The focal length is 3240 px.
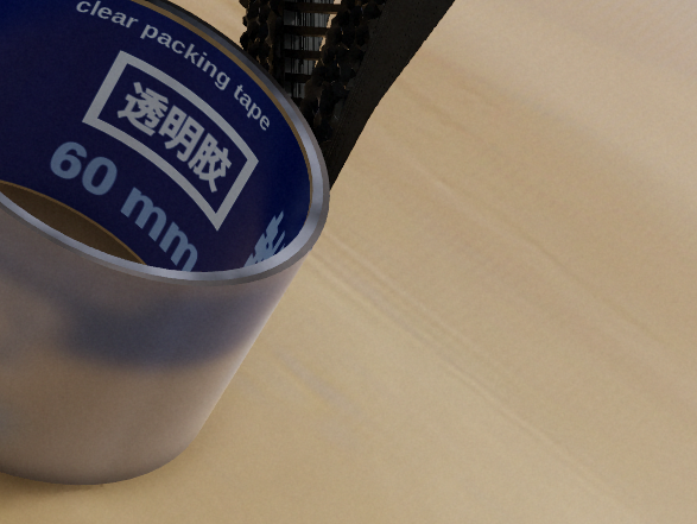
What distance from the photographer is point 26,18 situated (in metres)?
0.616

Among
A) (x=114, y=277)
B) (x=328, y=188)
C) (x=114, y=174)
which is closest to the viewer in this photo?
(x=114, y=277)

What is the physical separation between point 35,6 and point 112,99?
28 millimetres

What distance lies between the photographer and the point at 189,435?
60.8 centimetres

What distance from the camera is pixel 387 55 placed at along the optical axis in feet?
2.029

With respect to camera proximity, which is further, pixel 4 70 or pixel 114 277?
pixel 4 70

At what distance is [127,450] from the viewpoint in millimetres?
593

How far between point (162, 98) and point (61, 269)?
81mm

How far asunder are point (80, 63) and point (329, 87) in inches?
1.91

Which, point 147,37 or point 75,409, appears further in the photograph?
point 147,37

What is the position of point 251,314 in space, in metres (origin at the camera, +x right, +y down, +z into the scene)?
(-0.017, 0.009, 0.582)

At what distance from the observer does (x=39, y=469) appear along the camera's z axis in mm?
588

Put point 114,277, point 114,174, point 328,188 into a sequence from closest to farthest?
point 114,277 → point 328,188 → point 114,174

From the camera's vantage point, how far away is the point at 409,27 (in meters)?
0.618

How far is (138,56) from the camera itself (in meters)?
0.626

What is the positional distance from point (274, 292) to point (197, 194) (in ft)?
0.184

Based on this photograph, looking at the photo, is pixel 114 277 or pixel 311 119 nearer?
pixel 114 277

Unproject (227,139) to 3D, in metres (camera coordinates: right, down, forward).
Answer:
(-0.023, -0.024, 0.625)

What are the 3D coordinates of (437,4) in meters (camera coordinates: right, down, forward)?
(0.017, -0.049, 0.618)

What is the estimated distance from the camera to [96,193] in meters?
0.646

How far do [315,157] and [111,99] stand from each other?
4.9 cm

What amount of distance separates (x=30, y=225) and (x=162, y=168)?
8.5 centimetres

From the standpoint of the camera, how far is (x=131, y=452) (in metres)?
0.594
